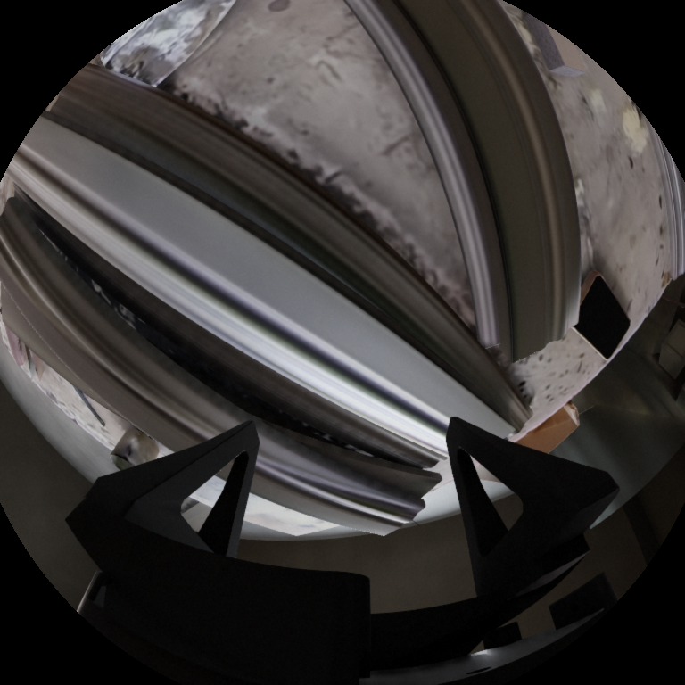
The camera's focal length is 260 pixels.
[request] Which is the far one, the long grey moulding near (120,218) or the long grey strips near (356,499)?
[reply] The long grey strips.
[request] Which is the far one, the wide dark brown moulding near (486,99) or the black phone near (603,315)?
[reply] The black phone.
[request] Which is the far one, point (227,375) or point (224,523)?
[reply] Point (227,375).
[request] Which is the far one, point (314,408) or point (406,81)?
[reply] Point (314,408).
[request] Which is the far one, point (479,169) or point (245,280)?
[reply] Point (245,280).
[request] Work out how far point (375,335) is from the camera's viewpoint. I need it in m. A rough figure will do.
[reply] Around 0.15 meters.
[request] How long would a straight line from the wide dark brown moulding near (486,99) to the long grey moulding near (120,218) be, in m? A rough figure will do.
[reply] My estimate is 0.21 meters.
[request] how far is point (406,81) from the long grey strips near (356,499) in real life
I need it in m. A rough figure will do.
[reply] Looks like 0.33 meters.
